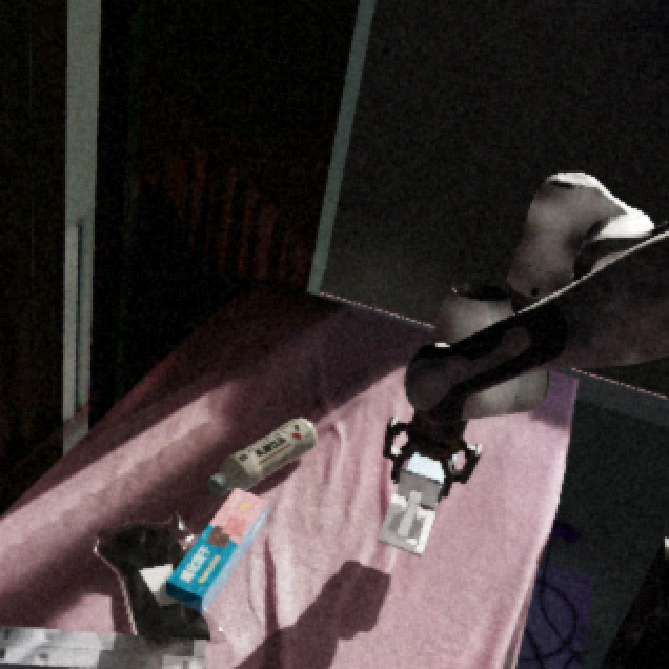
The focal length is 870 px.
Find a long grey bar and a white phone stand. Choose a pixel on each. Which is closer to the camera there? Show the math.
Long grey bar: at (163, 665), depth ≈ 109.5 cm
White phone stand: at (417, 522), depth ≈ 131.4 cm
Compare the depths: 109.5 < 131.4
Closer to the camera: long grey bar
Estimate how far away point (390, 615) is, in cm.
122.6
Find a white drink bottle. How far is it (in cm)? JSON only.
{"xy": [249, 472], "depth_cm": 137.8}
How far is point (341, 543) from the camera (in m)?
1.335
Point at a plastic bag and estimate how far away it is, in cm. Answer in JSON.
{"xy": [160, 611], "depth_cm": 115.5}
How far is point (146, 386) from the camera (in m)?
1.631
